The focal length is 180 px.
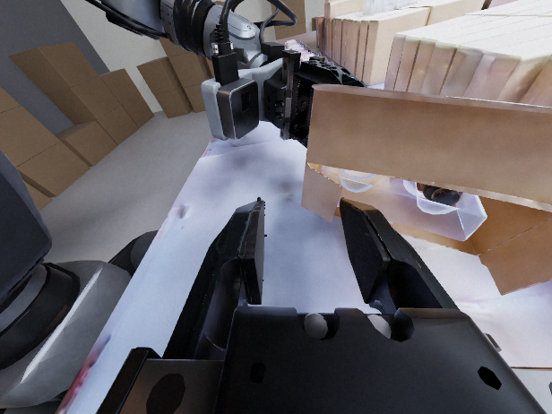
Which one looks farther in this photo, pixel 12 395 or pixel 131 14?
pixel 131 14

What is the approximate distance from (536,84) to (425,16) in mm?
318

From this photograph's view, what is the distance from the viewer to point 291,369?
0.022 meters

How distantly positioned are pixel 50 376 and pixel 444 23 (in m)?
0.630

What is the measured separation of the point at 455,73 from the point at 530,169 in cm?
21.2

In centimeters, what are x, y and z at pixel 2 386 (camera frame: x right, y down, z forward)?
(-22.9, 15.0, 15.9)

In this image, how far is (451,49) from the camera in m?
0.191

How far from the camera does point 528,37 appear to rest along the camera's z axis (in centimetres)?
16.1

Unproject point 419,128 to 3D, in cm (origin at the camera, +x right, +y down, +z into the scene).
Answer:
(4.8, -2.6, 6.0)

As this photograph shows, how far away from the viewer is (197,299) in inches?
2.10

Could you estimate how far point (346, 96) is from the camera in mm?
60

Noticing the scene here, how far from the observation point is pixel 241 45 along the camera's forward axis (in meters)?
0.217

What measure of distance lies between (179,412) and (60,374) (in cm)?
27.6

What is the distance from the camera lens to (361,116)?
0.063m

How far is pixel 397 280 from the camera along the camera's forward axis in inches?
2.24

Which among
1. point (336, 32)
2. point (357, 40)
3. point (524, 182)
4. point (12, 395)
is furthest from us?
point (336, 32)

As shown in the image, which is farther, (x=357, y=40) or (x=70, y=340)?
(x=357, y=40)
